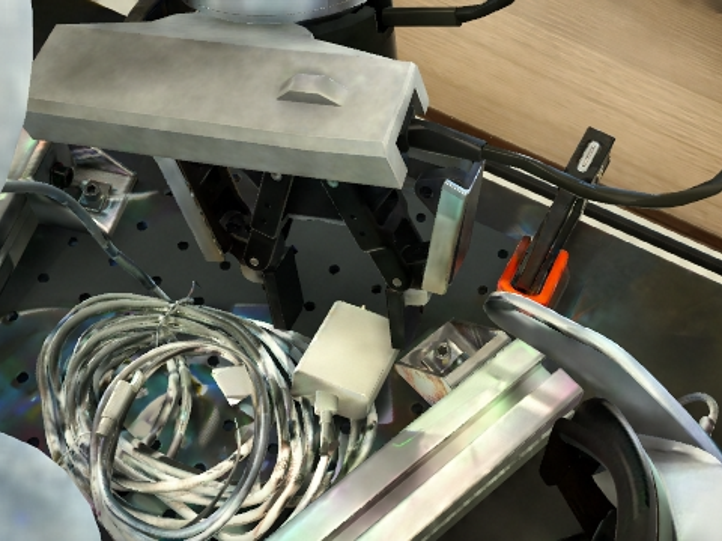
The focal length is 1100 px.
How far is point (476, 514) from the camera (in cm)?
52.9
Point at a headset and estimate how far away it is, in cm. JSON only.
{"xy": [655, 484], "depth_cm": 41.2}
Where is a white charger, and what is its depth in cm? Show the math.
Position in the image: (349, 343)
Edges: (311, 342), (384, 378)
Size in the image = sqrt((384 - 311)**2 + (378 - 342)**2) = 81 px
Physical size ~ 3.9 cm
Distance from the camera = focal length * physical size / size in the image = 1100 * 3.9 / 81 = 53.0 cm
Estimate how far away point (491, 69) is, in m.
0.771
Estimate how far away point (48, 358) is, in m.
0.507
